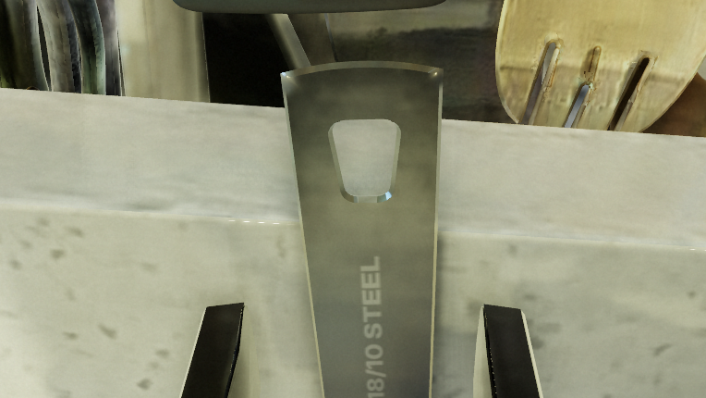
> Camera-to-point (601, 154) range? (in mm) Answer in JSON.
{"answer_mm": 149}
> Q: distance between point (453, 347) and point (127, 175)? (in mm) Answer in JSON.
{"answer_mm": 67}
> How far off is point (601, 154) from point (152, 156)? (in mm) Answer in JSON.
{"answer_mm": 86}
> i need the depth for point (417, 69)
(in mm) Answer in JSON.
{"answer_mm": 107}
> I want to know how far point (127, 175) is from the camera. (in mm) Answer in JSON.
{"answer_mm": 133}
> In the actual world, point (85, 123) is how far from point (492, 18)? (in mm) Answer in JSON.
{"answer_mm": 155}
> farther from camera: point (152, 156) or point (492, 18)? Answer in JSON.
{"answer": "point (492, 18)"}
